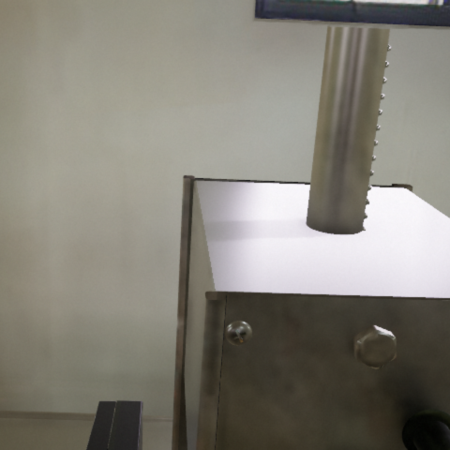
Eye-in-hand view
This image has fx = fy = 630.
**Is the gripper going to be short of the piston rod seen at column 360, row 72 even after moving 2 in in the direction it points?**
Yes

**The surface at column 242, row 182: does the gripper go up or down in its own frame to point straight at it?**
Up

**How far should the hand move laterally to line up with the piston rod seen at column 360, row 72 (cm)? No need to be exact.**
Right 9 cm

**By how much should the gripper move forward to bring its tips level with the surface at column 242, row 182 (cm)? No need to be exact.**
20 cm

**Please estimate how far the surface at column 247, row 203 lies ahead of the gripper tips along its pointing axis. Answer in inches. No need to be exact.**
6 in

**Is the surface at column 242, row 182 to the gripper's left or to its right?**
Right

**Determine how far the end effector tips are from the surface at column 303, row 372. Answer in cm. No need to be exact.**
7 cm

